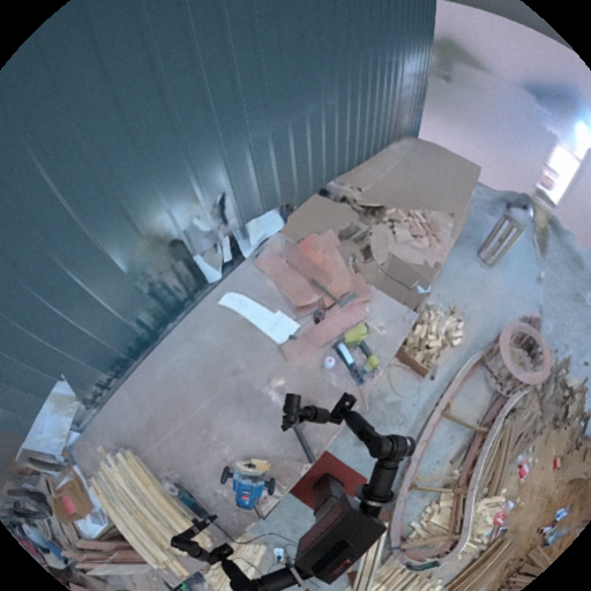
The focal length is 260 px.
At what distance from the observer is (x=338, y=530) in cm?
60.5

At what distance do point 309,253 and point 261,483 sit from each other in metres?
1.467

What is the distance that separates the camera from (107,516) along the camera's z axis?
0.906m

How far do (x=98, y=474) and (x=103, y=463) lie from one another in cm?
9.3

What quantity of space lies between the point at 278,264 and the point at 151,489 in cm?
167.8

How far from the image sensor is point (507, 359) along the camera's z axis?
5.431 feet

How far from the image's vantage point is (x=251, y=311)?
1637mm

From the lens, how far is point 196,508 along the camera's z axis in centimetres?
97.5

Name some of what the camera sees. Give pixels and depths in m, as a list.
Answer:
- brown slats [498, 449]: 1.425 m
- offcuts [420, 230]: 1.845 m

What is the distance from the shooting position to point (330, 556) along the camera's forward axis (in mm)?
456

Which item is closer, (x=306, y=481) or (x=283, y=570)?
(x=283, y=570)

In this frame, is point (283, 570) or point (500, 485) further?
point (500, 485)

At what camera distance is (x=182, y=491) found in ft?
3.355

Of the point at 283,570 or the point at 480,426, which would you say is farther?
the point at 480,426

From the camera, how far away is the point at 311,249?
5.905 feet

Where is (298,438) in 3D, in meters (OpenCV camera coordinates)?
(0.015, 0.746, 1.198)

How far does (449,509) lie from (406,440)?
5.298ft

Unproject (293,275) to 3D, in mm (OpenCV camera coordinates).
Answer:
(-11, -134, 1693)
